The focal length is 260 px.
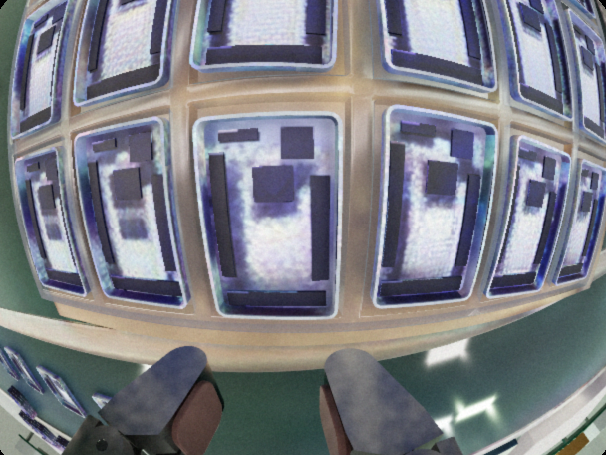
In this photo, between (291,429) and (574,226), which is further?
(291,429)

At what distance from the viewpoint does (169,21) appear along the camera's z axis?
0.084 m

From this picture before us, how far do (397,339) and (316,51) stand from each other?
0.183m

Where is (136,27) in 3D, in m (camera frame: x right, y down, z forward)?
(-0.088, -0.106, 0.087)

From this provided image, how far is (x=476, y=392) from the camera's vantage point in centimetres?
20.5

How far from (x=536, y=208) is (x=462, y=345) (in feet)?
0.426

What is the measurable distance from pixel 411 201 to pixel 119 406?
0.154 meters

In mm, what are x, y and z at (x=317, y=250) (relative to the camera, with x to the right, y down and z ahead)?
(7, 11, 124)

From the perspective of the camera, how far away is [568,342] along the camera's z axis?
199 mm

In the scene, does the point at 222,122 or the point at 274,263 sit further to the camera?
the point at 274,263

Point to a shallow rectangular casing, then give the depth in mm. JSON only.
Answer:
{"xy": [437, 154], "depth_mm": 111}

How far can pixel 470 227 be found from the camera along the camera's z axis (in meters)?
0.121

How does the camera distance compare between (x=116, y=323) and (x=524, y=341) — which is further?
(x=524, y=341)

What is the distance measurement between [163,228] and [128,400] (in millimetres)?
84

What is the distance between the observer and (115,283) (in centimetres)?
13.0

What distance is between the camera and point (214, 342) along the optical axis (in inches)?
5.97

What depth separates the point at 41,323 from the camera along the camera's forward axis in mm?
171

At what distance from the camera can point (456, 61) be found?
95 millimetres
